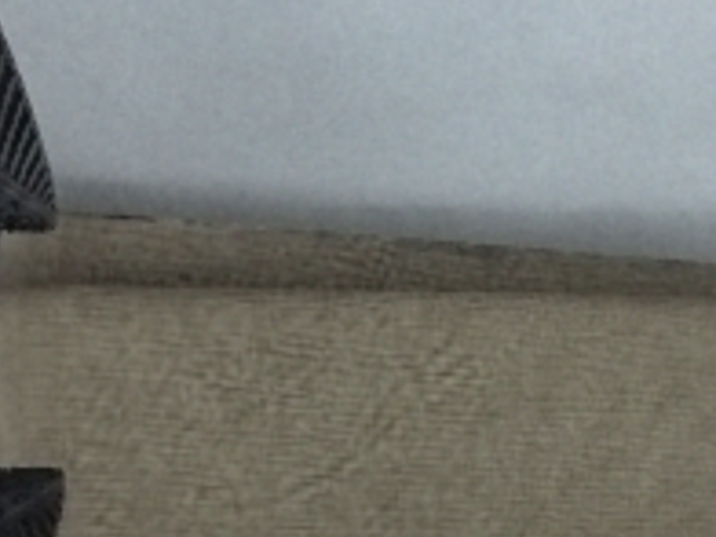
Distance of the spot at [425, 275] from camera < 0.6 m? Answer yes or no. yes
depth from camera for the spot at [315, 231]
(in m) 0.254
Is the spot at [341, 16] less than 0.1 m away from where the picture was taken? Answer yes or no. no
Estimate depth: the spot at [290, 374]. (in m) 0.240
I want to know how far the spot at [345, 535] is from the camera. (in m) 0.246
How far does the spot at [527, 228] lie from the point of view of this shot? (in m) 0.269
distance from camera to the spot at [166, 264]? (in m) 0.244
